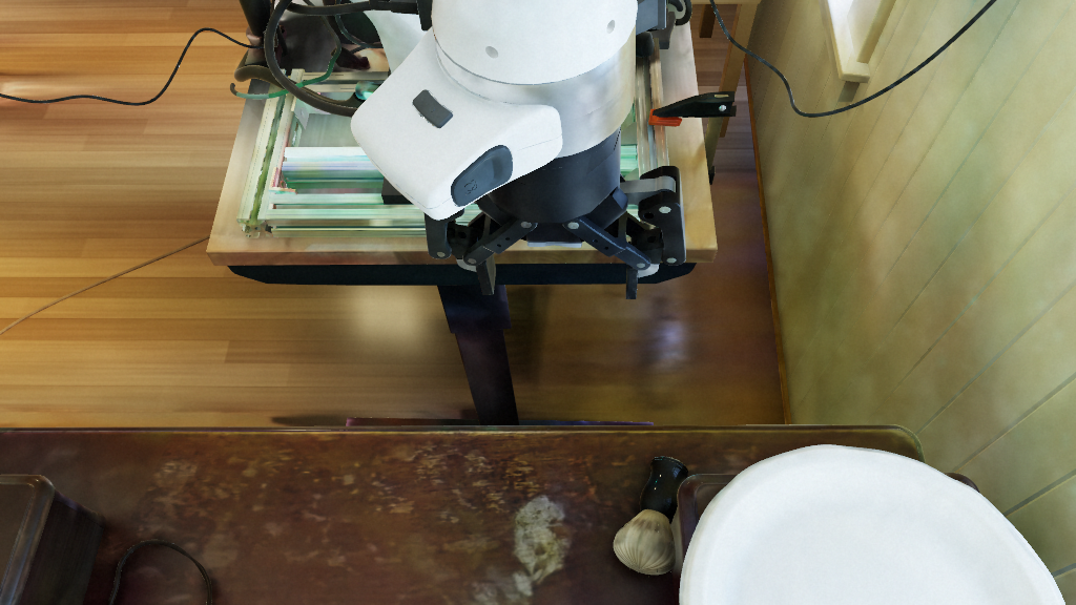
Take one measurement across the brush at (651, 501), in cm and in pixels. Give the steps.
True span ≈ 10.7 cm
Edges: (641, 573), (658, 456)
Span in pixels = √((658 − 641)² + (573 − 456)²) = 118 px
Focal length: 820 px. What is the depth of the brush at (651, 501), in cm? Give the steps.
Depth = focal length × true span ÷ span in pixels = 820 × 10.7 ÷ 118 = 74.4 cm
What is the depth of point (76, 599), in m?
0.734
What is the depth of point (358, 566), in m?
0.756
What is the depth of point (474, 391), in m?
1.360
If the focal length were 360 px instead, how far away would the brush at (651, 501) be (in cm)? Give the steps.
Depth = focal length × true span ÷ span in pixels = 360 × 10.7 ÷ 118 = 32.6 cm
